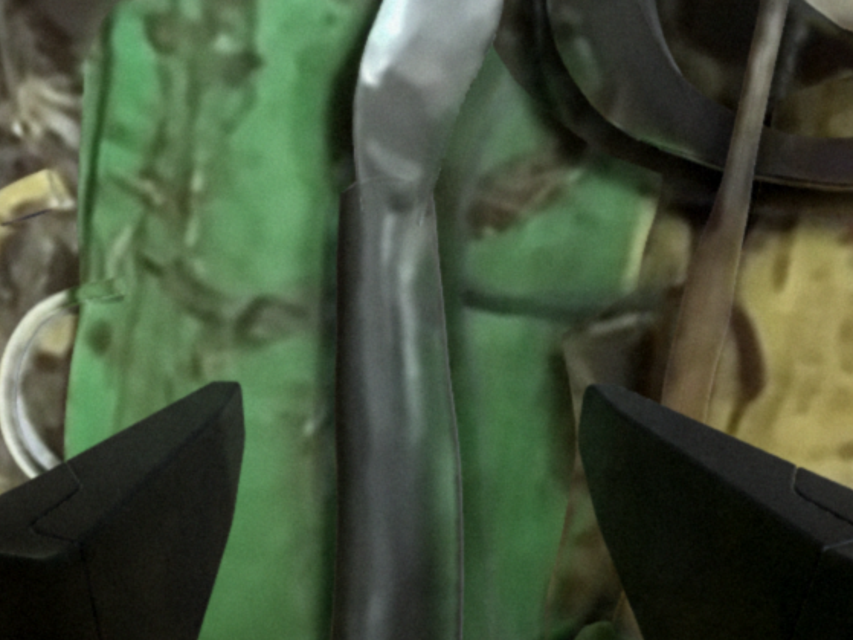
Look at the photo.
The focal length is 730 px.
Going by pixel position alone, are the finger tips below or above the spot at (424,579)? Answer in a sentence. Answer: In the image, the finger tips are above the spot at (424,579).
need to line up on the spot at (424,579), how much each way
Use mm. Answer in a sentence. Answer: For the TCP to aim directly at the spot at (424,579), the required in-plane correction is 6 millimeters to the right and 59 millimeters down.
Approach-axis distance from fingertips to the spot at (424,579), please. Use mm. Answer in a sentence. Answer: The approach-axis offset between the TCP and the spot at (424,579) is 31 millimeters.
